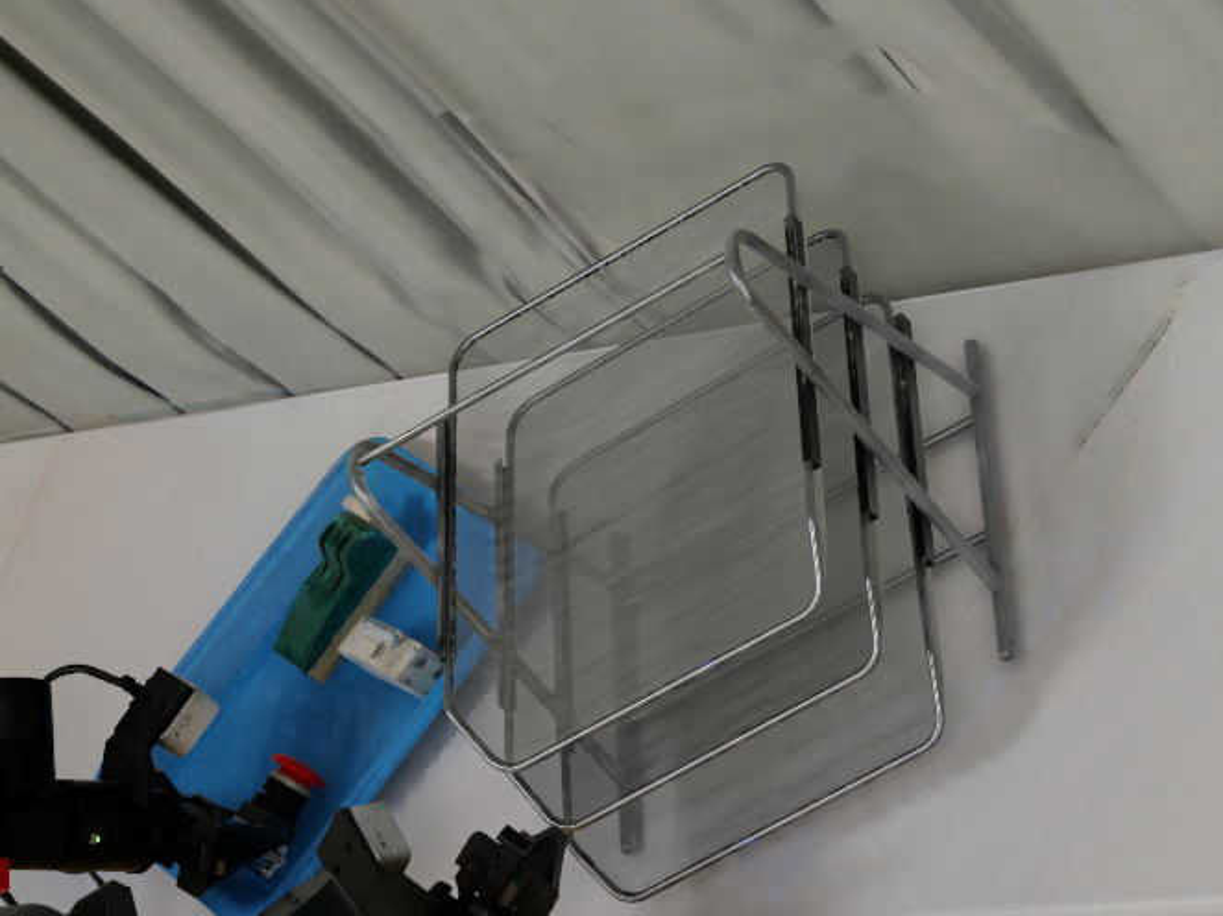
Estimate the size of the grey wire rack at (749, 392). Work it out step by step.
Actual size ~ 38.5 cm
Opposite edges: (443, 691), (982, 379)
Apparent size = sqrt((982 - 443)**2 + (691 - 379)**2) = 623 px
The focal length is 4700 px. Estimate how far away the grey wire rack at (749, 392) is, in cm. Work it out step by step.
Depth = focal length * actual size / apparent size = 4700 * 38.5 / 623 = 290.4 cm
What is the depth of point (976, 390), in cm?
287.5
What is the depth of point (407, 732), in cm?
299.2
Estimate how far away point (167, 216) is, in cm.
317.1
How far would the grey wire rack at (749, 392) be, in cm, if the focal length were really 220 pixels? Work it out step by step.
Depth = focal length * actual size / apparent size = 220 * 38.5 / 623 = 13.6 cm
